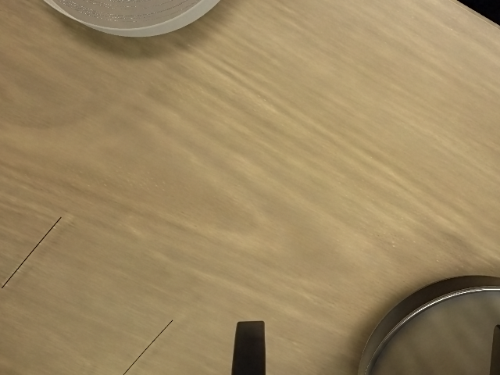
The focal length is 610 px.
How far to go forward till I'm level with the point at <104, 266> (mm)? 189
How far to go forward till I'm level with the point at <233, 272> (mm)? 189
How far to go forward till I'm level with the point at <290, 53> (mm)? 190
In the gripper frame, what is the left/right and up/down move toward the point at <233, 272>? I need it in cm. left by 4.9, then down by 4.6
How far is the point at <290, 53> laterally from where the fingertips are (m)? left by 0.016
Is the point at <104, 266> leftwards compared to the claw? Yes
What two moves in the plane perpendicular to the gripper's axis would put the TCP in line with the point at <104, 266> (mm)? left by 125, then down by 42
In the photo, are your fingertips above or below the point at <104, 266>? Below
